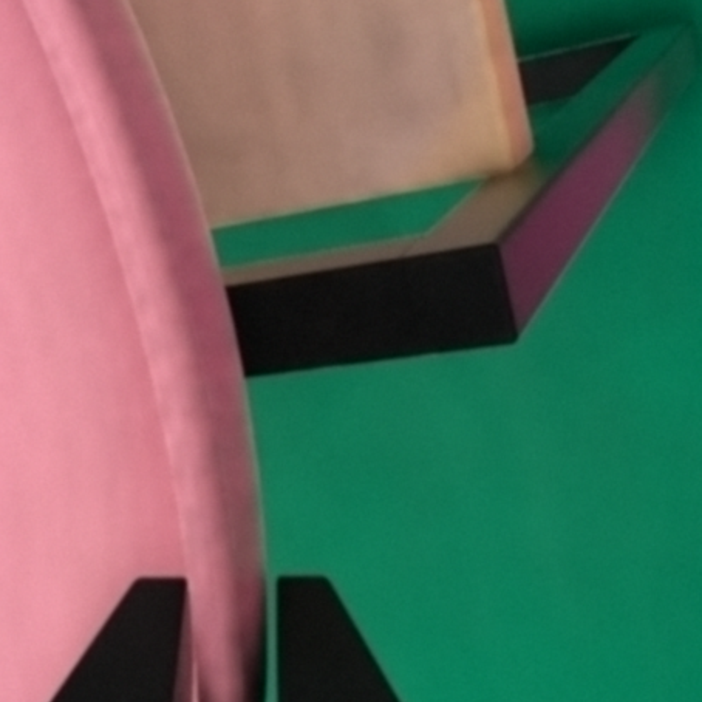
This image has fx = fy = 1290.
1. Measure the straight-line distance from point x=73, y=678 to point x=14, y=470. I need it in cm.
3.9
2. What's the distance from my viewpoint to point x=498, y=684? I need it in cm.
34.6
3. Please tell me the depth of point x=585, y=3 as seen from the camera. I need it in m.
0.280
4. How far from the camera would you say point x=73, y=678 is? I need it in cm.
7.4
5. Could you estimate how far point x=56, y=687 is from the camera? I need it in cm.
11.4
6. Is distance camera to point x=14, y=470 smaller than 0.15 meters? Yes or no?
Yes
